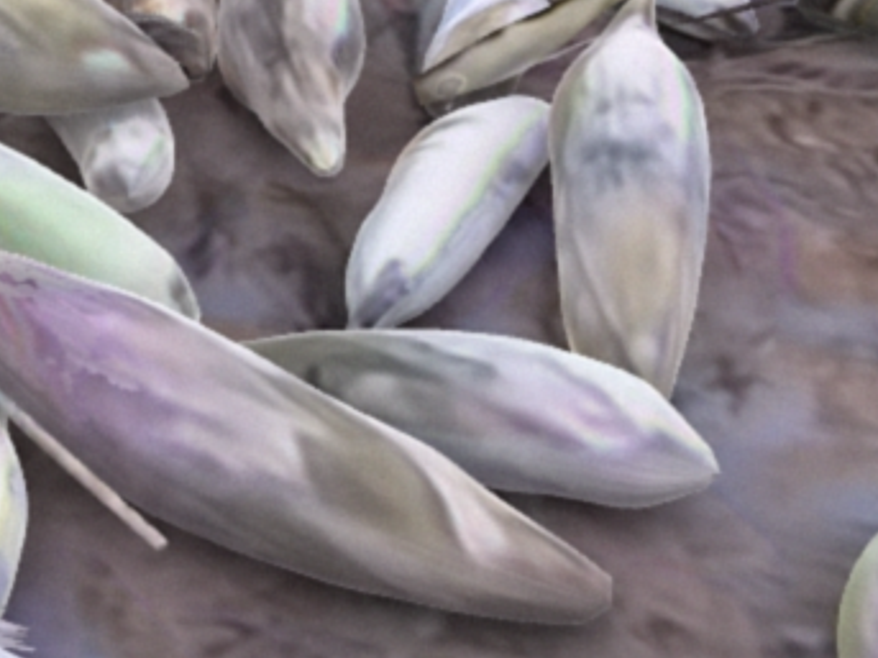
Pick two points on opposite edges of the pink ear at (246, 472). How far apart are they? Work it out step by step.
Physical span ≈ 5.9 cm
Edge pixels: (211, 539), (297, 379)
Span in the image = √((297 - 211)² + (539 - 379)²) = 182 px
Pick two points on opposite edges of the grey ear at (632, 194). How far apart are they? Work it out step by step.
Physical span ≈ 5.9 cm
Edge pixels: (553, 194), (708, 194)
Span in the image = 708 - 553 = 155 px
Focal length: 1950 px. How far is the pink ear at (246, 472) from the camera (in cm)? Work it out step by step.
Depth = focal length × physical span / span in the image = 1950 × 5.9 / 182 = 63.2 cm
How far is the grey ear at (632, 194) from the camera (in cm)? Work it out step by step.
Depth = focal length × physical span / span in the image = 1950 × 5.9 / 155 = 74.2 cm
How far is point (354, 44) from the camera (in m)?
0.81
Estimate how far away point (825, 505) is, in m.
0.69
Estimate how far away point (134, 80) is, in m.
0.76
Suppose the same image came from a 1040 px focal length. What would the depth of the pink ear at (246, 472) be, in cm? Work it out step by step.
Depth = focal length × physical span / span in the image = 1040 × 5.9 / 182 = 33.7 cm
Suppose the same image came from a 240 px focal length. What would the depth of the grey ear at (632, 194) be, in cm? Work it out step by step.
Depth = focal length × physical span / span in the image = 240 × 5.9 / 155 = 9.1 cm
